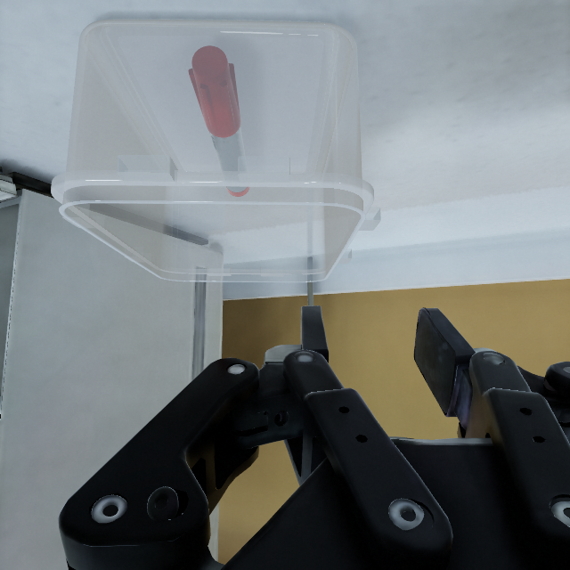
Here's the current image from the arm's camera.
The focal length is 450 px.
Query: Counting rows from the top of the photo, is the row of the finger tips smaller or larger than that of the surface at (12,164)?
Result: larger
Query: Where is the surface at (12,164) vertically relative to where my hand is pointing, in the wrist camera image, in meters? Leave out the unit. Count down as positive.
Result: -0.045
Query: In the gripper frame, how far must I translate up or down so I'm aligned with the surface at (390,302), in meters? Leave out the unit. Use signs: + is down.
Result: 0.143
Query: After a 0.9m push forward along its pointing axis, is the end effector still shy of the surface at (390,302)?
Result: no
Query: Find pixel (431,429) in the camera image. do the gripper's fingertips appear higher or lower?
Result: higher
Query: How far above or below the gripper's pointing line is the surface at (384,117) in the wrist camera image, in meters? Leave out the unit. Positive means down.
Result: -0.075
